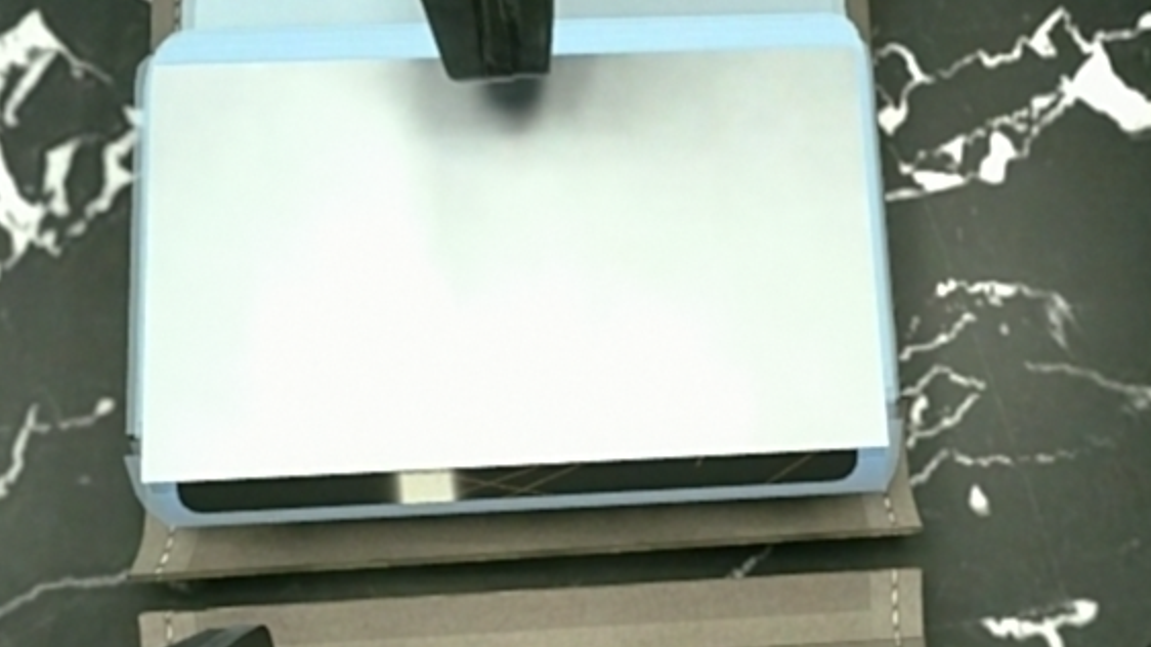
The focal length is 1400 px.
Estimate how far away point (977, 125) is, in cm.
21.1
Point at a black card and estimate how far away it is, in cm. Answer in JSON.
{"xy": [390, 484], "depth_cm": 17.5}
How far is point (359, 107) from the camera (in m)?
0.18
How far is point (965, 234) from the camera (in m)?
0.21
